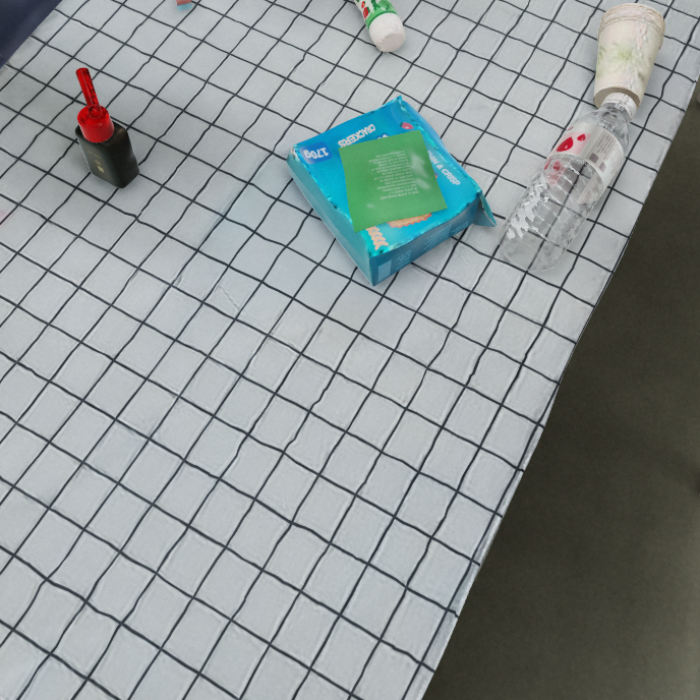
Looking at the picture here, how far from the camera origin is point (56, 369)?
31.01 inches

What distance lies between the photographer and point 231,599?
2.296 ft

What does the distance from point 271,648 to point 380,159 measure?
18.39 inches

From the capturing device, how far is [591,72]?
94.4 cm

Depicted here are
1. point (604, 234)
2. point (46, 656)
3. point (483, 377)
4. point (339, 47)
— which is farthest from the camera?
point (339, 47)

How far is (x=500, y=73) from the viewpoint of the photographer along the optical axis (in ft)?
3.095

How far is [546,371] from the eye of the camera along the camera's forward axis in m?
0.786

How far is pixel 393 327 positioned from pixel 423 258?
83 mm

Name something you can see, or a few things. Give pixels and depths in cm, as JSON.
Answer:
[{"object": "blue cracker box", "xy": [457, 185], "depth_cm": 81.7}, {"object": "clear plastic water bottle", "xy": [574, 183], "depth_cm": 80.4}, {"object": "black bottle", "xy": [100, 161], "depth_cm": 83.7}, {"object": "flat green packet", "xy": [408, 178], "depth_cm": 81.3}]

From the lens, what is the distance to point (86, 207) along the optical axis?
866mm

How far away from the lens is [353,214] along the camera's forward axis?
0.800 m

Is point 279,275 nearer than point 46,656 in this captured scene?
No

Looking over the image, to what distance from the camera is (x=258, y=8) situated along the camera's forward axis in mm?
986

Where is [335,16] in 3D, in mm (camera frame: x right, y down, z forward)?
(-17, -394, 977)

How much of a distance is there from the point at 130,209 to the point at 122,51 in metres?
0.220

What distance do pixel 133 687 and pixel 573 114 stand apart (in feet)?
2.374

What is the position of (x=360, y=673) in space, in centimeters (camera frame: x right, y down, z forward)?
(0.9, 26.1, 67.5)

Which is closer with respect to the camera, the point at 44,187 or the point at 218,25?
the point at 44,187
